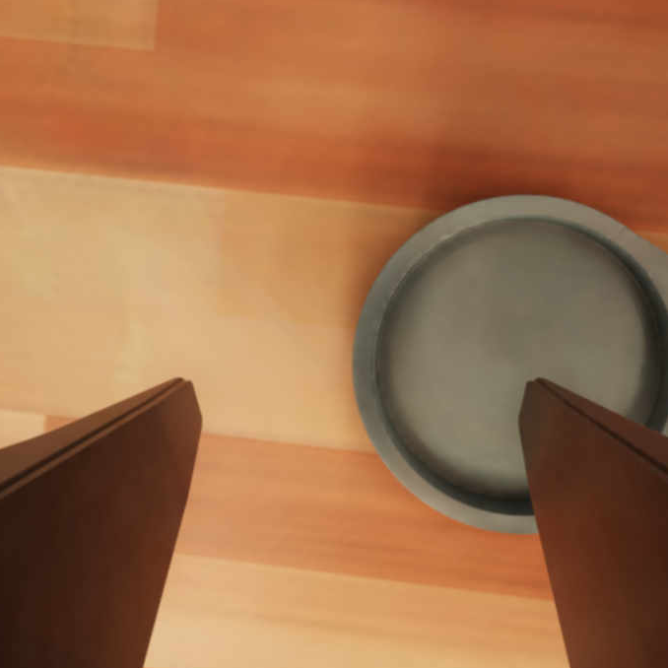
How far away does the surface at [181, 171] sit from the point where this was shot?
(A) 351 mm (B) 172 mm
B

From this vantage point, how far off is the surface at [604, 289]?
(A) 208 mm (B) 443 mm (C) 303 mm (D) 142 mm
D

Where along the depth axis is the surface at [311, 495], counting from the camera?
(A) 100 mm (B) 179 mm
B

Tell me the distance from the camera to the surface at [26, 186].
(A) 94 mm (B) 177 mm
B

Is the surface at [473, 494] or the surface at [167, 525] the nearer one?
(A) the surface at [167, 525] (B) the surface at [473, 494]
A

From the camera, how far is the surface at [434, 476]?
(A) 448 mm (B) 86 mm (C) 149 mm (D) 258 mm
C

